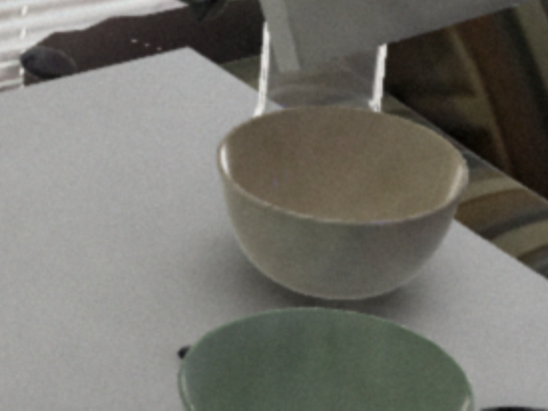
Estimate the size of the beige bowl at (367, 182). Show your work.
True span ≈ 13.6 cm
Edges: (225, 202), (459, 202)
Span in the image = 459 − 225 = 234 px
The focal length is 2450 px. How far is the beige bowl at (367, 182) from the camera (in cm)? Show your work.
Depth = focal length × true span ÷ span in the image = 2450 × 13.6 ÷ 234 = 142.4 cm
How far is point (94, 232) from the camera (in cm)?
151.1
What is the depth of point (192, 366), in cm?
125.2
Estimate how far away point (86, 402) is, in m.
1.340
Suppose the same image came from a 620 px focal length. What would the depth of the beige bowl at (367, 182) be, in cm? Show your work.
Depth = focal length × true span ÷ span in the image = 620 × 13.6 ÷ 234 = 36.0 cm
